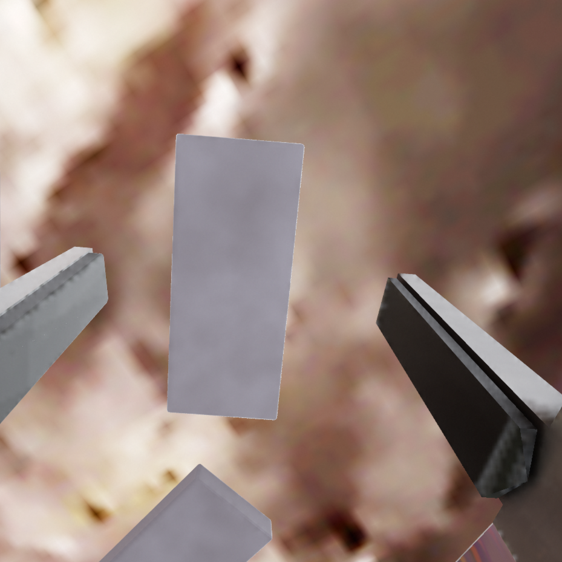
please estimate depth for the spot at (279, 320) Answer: 11.2 centimeters
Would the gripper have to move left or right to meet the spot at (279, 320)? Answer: right
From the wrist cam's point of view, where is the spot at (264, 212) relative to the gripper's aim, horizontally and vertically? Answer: right: 0.5 centimeters and up: 1.1 centimeters
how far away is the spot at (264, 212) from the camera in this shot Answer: 10.5 centimeters
